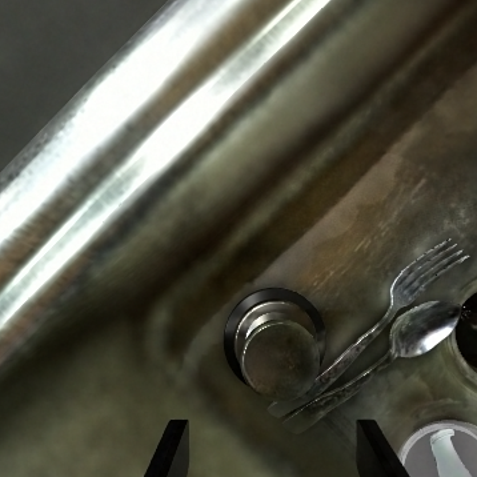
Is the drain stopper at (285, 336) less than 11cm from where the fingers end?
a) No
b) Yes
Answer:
b
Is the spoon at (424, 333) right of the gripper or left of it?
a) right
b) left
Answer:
a
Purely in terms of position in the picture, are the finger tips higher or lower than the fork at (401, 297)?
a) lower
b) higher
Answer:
a
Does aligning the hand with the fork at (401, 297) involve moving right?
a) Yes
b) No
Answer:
a
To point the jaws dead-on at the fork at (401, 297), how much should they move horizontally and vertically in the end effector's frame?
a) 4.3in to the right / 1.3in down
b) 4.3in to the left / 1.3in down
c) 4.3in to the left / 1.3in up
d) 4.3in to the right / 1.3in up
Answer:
d
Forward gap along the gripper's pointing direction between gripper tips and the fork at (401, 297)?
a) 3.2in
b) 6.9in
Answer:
a
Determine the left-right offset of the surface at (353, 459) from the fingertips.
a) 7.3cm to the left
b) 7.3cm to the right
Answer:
b
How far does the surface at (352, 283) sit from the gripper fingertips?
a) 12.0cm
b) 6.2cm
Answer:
a
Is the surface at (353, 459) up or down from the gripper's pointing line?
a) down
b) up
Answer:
a
